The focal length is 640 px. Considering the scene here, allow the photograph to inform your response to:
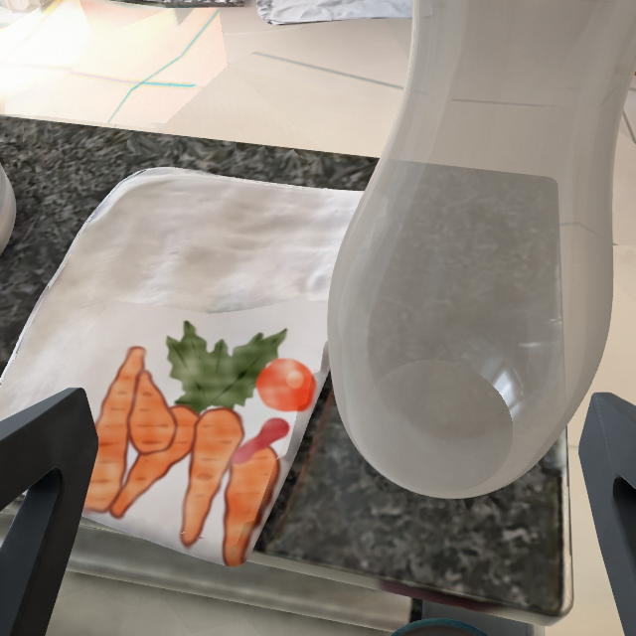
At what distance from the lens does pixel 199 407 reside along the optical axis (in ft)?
0.938

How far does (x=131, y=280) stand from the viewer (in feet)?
1.077

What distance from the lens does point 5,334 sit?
0.335m

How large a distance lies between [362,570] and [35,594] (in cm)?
18.0

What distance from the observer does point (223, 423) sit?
28.1 centimetres

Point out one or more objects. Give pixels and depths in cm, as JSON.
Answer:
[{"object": "clear bottle", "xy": [476, 216], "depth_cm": 15.5}]

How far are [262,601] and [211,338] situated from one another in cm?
17.0

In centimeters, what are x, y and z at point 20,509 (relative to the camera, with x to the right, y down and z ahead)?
(-4.8, 3.1, 10.4)

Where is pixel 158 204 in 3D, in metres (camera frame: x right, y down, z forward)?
(-0.088, -0.063, 0.353)

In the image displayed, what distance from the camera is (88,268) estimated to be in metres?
0.333

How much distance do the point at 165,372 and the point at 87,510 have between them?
0.068 metres

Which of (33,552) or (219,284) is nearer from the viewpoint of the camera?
(33,552)

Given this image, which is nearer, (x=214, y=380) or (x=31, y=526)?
(x=31, y=526)

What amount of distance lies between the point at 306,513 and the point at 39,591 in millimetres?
181

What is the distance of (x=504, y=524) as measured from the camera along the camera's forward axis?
266 millimetres

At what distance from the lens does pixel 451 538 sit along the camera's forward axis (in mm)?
263

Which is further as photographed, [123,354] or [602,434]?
[123,354]

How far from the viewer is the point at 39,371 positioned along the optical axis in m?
0.293
